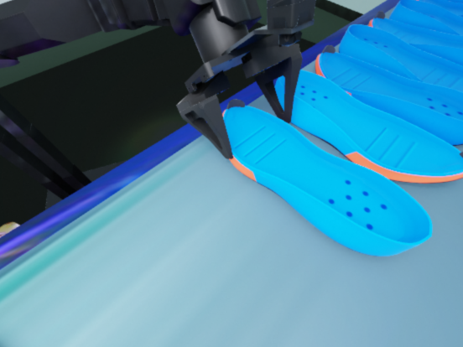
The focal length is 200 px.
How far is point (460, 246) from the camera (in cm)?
19.5
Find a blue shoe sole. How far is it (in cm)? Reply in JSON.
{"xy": [352, 211], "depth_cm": 19.1}
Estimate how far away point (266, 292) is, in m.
0.179
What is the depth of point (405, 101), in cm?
25.8
